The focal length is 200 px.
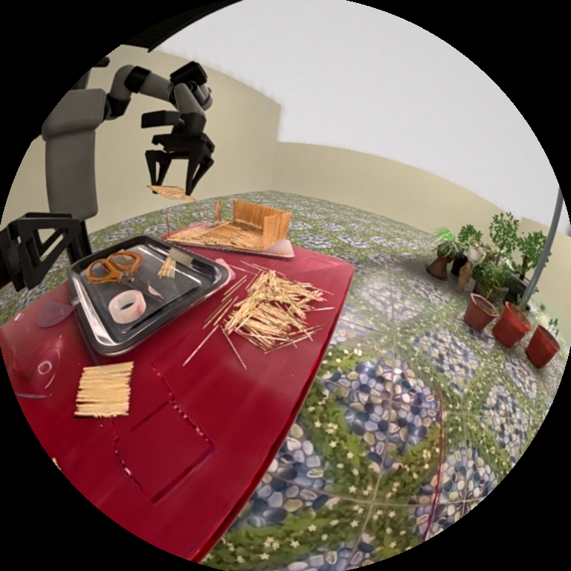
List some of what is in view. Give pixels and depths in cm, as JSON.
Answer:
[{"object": "tape roll", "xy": [125, 296], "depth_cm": 20.1}, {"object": "plain stick panel", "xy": [100, 392], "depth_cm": 10.7}, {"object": "flat stick panel", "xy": [169, 194], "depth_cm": 28.9}, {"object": "purple protractor", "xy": [59, 310], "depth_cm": 15.9}, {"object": "orange handled scissors", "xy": [111, 266], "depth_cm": 24.6}, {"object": "stick model house", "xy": [272, 222], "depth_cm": 36.7}]

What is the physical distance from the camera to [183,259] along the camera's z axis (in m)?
0.312

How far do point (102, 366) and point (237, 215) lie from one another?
1.496 ft

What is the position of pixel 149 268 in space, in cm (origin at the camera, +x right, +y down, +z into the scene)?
(-23.1, -2.8, 28.6)

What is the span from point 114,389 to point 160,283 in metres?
0.173

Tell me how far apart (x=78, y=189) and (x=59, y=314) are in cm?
43.8

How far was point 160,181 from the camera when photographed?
27.5cm

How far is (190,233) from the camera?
0.433m

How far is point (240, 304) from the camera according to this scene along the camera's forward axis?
0.246m

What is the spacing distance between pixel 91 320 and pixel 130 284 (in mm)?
86

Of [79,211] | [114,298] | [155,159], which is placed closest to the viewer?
[114,298]

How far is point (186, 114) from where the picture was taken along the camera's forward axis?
21.4 cm

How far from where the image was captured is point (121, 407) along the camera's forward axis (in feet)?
0.346

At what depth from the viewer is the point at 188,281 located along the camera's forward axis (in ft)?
0.889

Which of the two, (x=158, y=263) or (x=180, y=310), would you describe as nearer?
(x=180, y=310)

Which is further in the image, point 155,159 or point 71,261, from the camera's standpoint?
point 71,261

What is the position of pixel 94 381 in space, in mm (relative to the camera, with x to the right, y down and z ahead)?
(-181, 91, 112)

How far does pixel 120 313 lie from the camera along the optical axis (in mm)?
173
